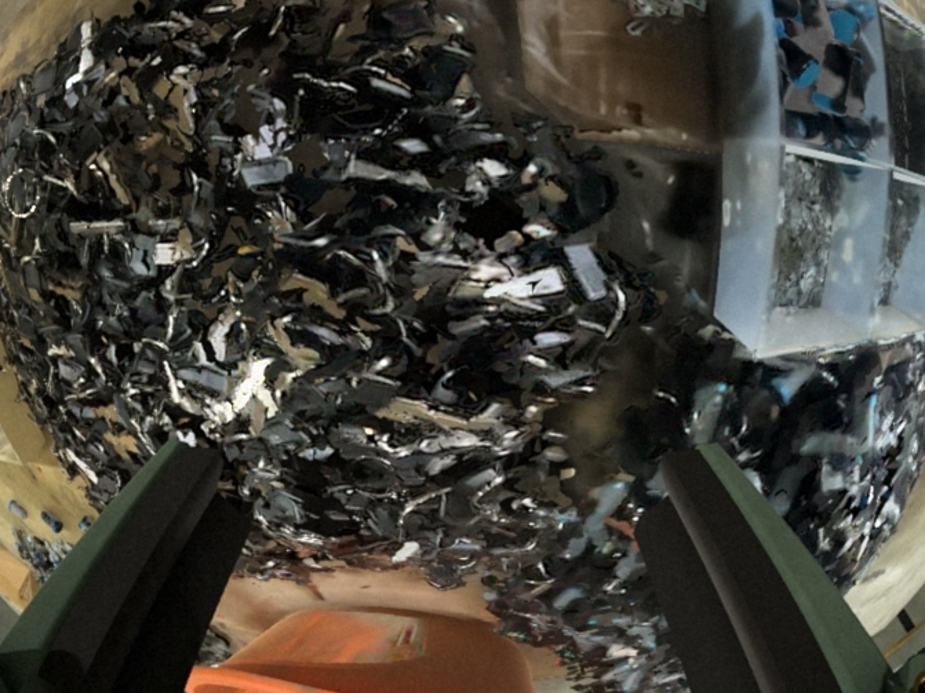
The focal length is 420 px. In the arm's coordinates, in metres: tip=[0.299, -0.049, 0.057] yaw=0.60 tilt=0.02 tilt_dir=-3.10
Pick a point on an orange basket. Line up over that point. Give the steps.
Orange basket: at (477, 692)
Where the gripper would land: (451, 328)
Offset right in the image ≈ 0.018 m
Offset up in the image ≈ -0.245 m
Image right, in the arm's axes = (cos(yaw), sin(yaw)) = (cos(0.60), sin(0.60)) = (0.825, 0.565)
Image up, in the arm's axes = (-sin(yaw), cos(yaw)) = (-0.565, 0.825)
Move = offset right × image right + offset up × image up = 0.018 × (0.825, 0.565) + (-0.245) × (-0.565, 0.825) = (0.153, -0.192) m
Target = tip + move = (0.299, -0.049) + (0.153, -0.192) = (0.452, -0.241) m
Length of the move = √(0.153² + (-0.192)²) = 0.246 m
Lined up to begin with (within 0.02 m)? 0.246 ≥ 0.02, so no
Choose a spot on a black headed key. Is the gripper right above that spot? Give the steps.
Black headed key: at (17, 185)
Where the gripper would land: (451, 328)
Offset right in the image ≈ -0.219 m
Offset up in the image ≈ 0.078 m
Image right, in the arm's axes = (cos(yaw), sin(yaw)) = (cos(0.60), sin(0.60)) = (0.825, 0.565)
Image up, in the arm's axes = (-sin(yaw), cos(yaw)) = (-0.565, 0.825)
Move = offset right × image right + offset up × image up = -0.219 × (0.825, 0.565) + 0.078 × (-0.565, 0.825) = (-0.225, -0.059) m
Target = tip + move = (0.299, -0.049) + (-0.225, -0.059) = (0.074, -0.108) m
Length of the move = √((-0.225)² + (-0.059)²) = 0.233 m
Lined up (within 0.02 m)? 0.233 ≥ 0.02, so no
